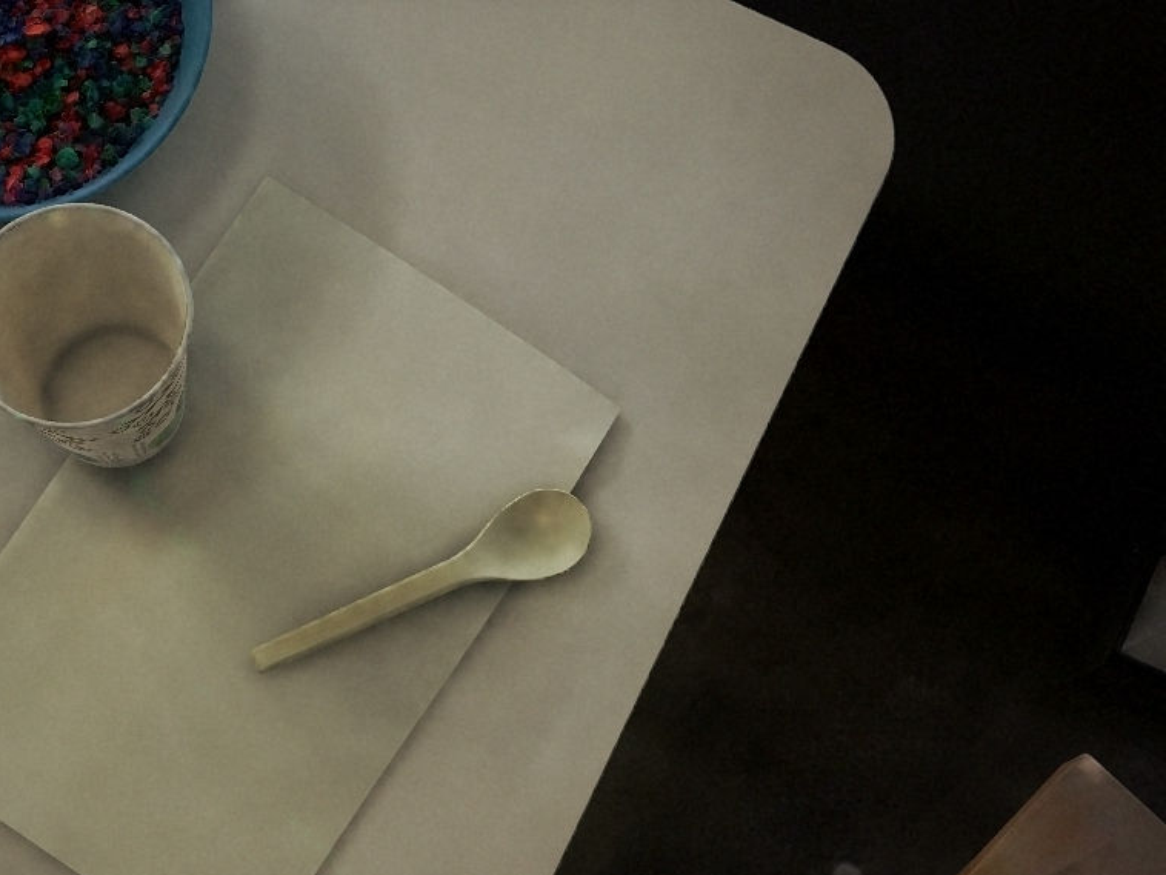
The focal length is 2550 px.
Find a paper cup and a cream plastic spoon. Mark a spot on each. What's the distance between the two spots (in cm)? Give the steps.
Paper cup: pixel (62, 299), depth: about 101.7 cm
Cream plastic spoon: pixel (553, 520), depth: about 103.8 cm
Gap in the image plane: about 21.6 cm
Depth gap = 103.8 - 101.7 = 2.1 cm
Distance = sqrt(gap in the image plane^2 + depth gap^2) = sqrt(21.6^2 + 2.1^2) = 21.7 cm
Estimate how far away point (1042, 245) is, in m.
1.346
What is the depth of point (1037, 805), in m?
0.951
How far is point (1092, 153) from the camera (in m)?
1.350
